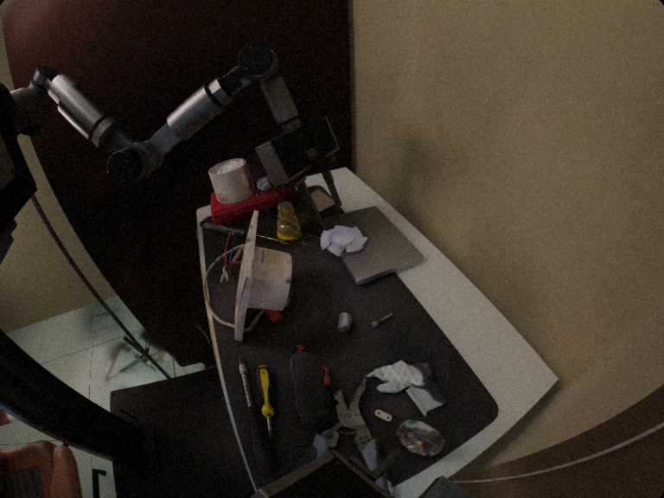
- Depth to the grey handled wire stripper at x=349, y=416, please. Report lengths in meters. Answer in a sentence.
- That's 0.33 m.
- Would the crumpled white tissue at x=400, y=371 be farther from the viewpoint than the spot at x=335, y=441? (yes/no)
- Yes
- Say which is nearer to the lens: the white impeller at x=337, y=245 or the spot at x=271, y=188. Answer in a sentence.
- The closer one is the white impeller at x=337, y=245.
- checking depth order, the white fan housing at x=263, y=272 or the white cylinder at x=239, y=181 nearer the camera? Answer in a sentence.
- The white fan housing is the nearer one.
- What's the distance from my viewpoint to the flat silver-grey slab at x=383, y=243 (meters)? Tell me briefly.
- Somewhere near 0.58 m.
